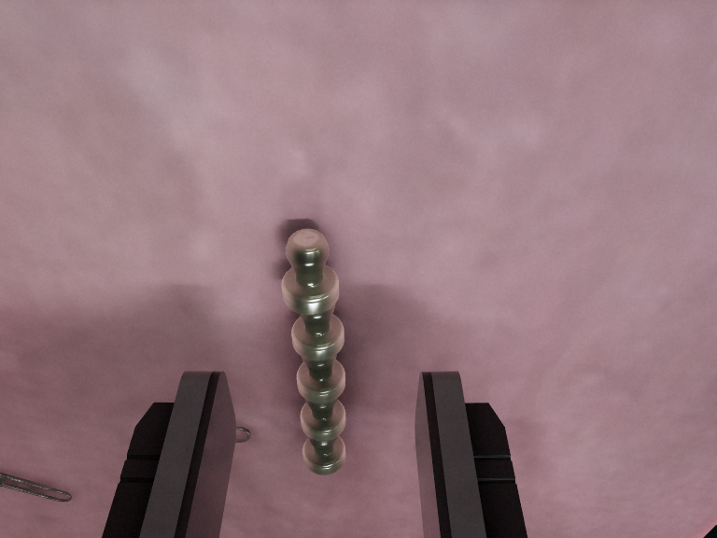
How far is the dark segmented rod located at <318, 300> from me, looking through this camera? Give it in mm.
128

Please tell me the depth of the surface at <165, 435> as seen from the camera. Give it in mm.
111

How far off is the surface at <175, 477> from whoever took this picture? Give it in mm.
101

